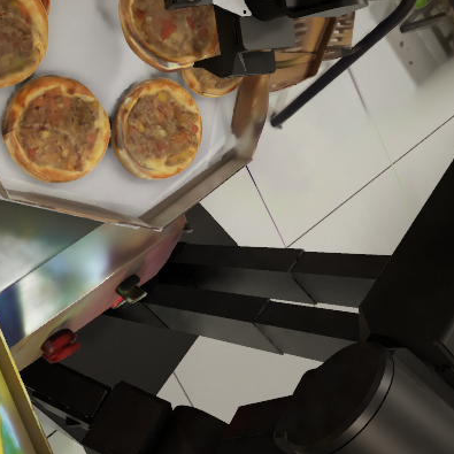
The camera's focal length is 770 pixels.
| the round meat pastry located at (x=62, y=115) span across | 10.4 centimetres |
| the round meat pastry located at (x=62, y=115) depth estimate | 73.7 centimetres |
